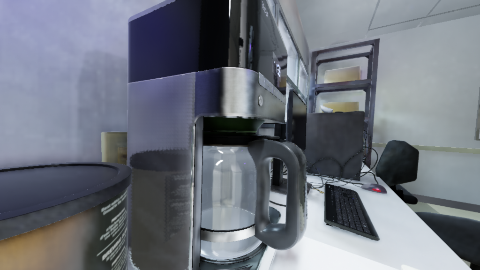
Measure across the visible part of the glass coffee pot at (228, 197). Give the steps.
Physical size ≈ 15.4 cm
Edges: (253, 249), (256, 134)
Size in pixels = √((256 - 253)² + (249 - 134)²) = 115 px
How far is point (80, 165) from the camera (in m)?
0.201
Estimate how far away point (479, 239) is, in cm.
86.1
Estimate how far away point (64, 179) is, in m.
0.150
